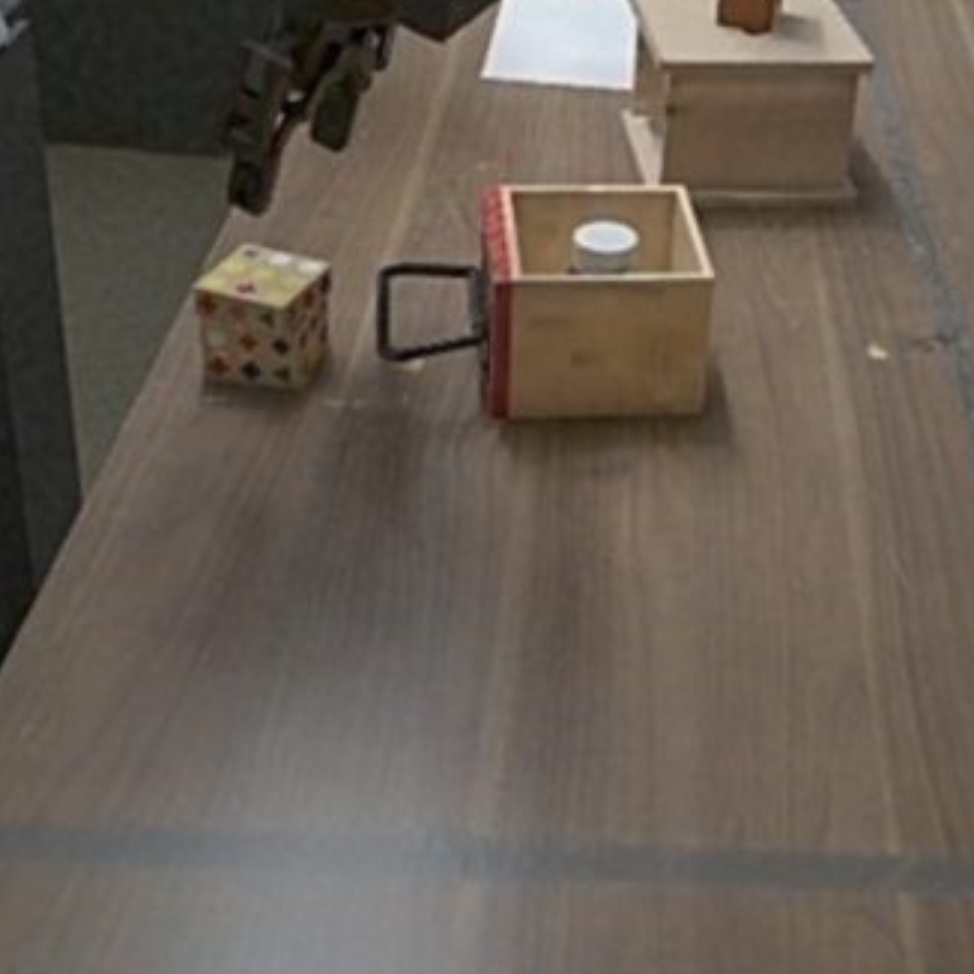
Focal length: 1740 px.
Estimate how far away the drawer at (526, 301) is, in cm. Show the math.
Real size ~ 19.4 cm
Edge pixels: (377, 301), (711, 301)
Size in the image = 711 - 377 = 334 px
Distance = focal length * real size / size in the image = 1740 * 19.4 / 334 = 101.1 cm
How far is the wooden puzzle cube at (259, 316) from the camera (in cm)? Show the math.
Real size ~ 7.9 cm
Edge pixels: (255, 384), (264, 248)
Size in the image = sqrt((264 - 255)**2 + (384 - 248)**2) = 136 px
Distance = focal length * real size / size in the image = 1740 * 7.9 / 136 = 101.1 cm
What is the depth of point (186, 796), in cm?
71.2
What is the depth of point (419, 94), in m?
1.354
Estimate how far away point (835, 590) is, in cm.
86.3
